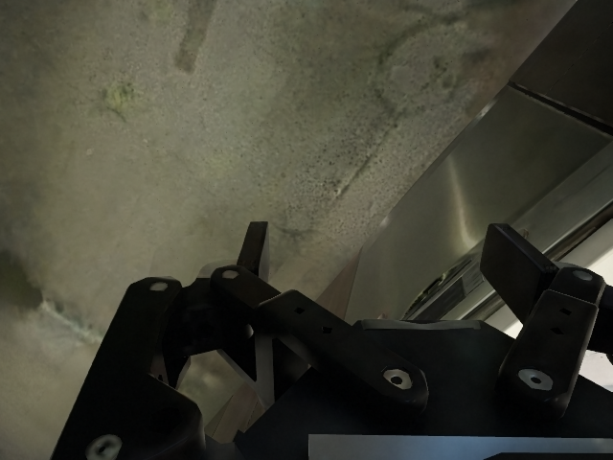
Range to the dark panel near (574, 38)? Answer: About 0.79 m.
What's the depth of point (301, 238) in this frame? Answer: About 1.45 m.
Depth to point (273, 109), please. Answer: About 1.28 m.
Less than 0.6 m from the camera: is that where point (320, 95) is? Yes or no? Answer: No.
Work out how far point (132, 40) is from the camera's viewpoint. Answer: About 1.29 m.
how far is it point (65, 145) to the dark panel near (574, 38) Answer: About 1.62 m.
Depth estimate for point (78, 454), please. Answer: About 0.06 m.
